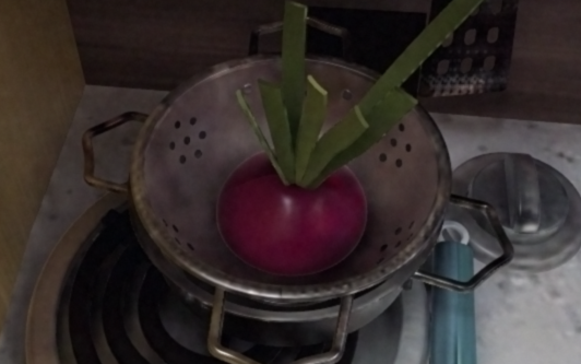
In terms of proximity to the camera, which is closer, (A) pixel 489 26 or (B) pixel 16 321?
(A) pixel 489 26

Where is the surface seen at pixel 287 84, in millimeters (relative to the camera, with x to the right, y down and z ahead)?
(-1, -27, 228)

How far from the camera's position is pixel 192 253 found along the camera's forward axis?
0.250m

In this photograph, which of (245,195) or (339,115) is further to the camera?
(339,115)

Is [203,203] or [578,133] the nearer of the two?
[203,203]

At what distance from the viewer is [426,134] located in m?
0.261

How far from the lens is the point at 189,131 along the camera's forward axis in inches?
10.81

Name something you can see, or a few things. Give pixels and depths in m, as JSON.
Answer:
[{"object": "onion", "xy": [315, 229], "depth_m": 0.252}, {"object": "slotted turner", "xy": [481, 81], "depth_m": 0.263}]

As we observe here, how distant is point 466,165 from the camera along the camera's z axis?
1.056ft

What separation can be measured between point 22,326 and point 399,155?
140 millimetres

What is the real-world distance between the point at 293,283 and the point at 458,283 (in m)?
0.050

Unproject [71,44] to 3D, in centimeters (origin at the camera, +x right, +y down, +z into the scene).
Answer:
(-8.8, -5.5, 32.9)

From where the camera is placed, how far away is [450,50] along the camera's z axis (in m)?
0.258

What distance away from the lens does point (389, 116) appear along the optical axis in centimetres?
20.0

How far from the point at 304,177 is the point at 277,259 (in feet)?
0.092

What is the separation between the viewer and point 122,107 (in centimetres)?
34.5

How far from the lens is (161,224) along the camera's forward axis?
235 mm

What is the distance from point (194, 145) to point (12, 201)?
67mm
